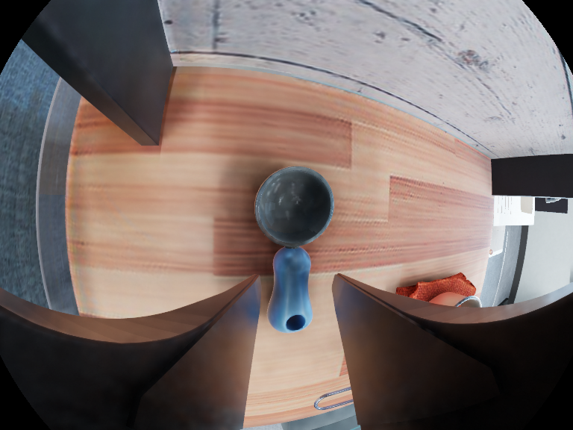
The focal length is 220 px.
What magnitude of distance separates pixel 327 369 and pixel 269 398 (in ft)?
0.157

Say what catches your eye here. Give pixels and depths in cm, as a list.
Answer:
- scoop [302,217]: 11.2 cm

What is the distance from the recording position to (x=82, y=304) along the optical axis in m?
0.082

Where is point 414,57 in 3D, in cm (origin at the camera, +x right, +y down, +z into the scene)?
(6.0, -7.4, 7.2)

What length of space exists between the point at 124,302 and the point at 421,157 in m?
0.217

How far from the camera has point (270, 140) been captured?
108 millimetres

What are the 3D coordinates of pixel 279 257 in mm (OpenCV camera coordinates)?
(-3, 19, 99)

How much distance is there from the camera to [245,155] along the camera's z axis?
0.106 meters

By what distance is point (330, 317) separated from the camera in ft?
0.415

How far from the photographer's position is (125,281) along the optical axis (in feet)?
0.299

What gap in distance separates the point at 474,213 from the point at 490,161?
85mm

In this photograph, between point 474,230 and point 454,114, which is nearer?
point 454,114

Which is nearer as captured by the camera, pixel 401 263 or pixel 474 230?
pixel 401 263

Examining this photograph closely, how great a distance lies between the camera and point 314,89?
0.113 meters

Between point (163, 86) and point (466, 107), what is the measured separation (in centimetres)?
18.1

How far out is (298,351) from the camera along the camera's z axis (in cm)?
12.2

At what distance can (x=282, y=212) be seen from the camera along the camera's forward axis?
111 millimetres

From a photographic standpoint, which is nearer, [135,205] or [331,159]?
[135,205]
